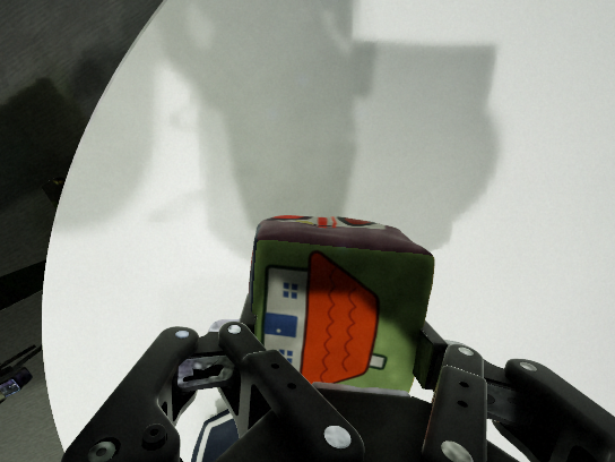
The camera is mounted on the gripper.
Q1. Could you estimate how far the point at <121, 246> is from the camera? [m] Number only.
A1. 0.248

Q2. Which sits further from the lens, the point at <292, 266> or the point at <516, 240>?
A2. point at <516, 240>

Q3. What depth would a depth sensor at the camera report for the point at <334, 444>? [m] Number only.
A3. 0.062

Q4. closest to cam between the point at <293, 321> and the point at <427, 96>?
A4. point at <293, 321>

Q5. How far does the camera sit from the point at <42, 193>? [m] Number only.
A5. 0.896

